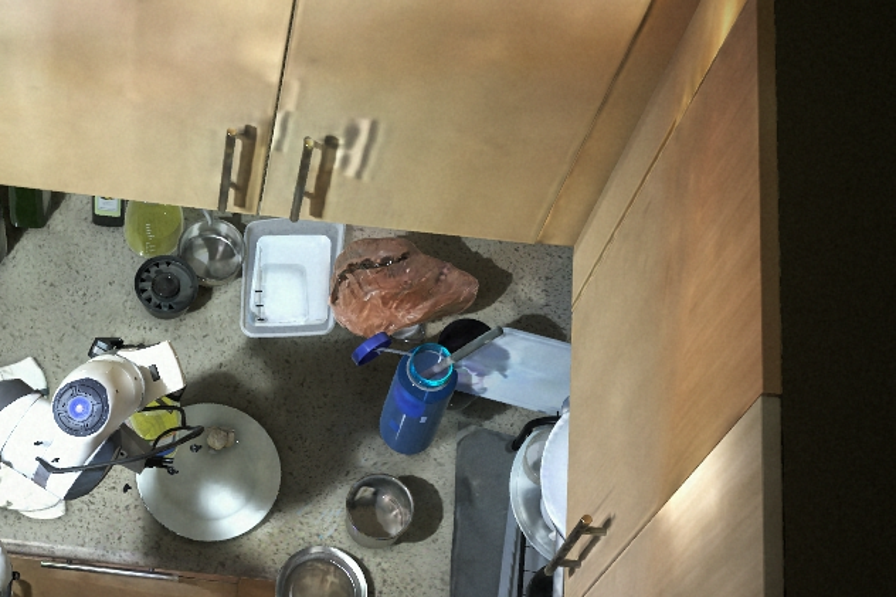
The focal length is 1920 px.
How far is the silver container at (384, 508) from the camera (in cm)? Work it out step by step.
Physical span ≈ 11.6 cm
Edge pixels: (379, 473), (379, 548)
Apparent span = 548 − 473 = 75 px
Distance = focal length × physical span ÷ apparent span = 1920 × 11.6 ÷ 75 = 297.0 cm
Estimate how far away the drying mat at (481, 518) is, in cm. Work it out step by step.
Physical span ≈ 8.2 cm
Edge pixels: (453, 516), (505, 521)
Apparent span = √((505 − 453)² + (521 − 516)²) = 52 px
Distance = focal length × physical span ÷ apparent span = 1920 × 8.2 ÷ 52 = 302.8 cm
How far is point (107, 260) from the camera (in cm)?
309.2
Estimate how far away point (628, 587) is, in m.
2.02
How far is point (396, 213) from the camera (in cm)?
247.7
